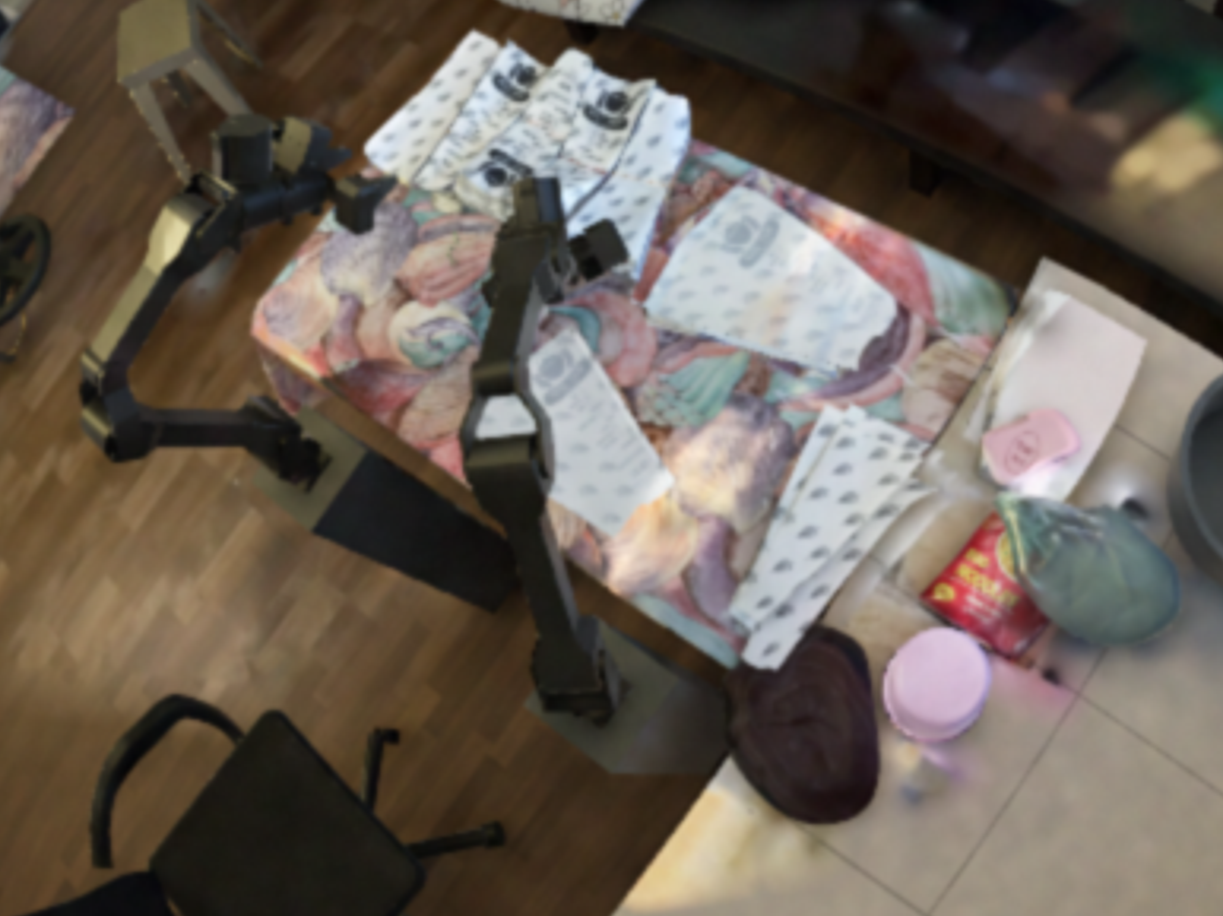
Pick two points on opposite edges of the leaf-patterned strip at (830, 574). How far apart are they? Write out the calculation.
True span ≈ 28.9 cm
Endpoints: (751, 664), (916, 479)
Span in pixels = √((916 − 751)² + (664 − 479)²) = 248 px
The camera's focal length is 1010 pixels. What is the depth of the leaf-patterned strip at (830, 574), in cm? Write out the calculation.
Distance = focal length × true span / span in pixels = 1010 × 28.9 / 248 = 117.7 cm
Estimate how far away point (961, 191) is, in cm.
197.7
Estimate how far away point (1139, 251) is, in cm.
151.2
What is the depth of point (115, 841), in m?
2.191
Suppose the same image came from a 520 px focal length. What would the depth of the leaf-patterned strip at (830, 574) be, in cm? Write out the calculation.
Distance = focal length × true span / span in pixels = 520 × 28.9 / 248 = 60.6 cm
